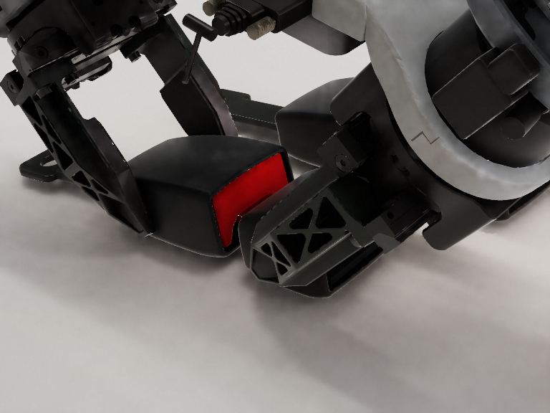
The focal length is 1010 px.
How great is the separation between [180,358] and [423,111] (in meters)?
0.130

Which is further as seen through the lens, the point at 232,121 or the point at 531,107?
the point at 232,121

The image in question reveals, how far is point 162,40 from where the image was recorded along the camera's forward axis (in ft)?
1.489

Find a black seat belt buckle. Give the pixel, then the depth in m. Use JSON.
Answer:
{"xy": [180, 193], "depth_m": 0.399}

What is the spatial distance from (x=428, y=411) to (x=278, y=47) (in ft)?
1.136

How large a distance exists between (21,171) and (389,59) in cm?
26.1

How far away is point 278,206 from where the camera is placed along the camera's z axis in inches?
13.55

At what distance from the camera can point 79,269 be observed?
421 millimetres

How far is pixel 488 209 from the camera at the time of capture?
1.003 feet

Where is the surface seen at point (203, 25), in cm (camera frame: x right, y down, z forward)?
(-2.0, -5.2, 28.8)

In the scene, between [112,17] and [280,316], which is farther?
[112,17]

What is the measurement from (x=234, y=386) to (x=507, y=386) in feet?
0.292

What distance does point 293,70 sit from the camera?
0.577 meters

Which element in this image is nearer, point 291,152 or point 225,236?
point 225,236

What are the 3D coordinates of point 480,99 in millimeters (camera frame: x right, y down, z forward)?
(54, -28, 265)

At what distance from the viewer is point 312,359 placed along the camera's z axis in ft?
1.124

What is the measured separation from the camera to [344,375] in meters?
0.332

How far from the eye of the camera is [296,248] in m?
0.342
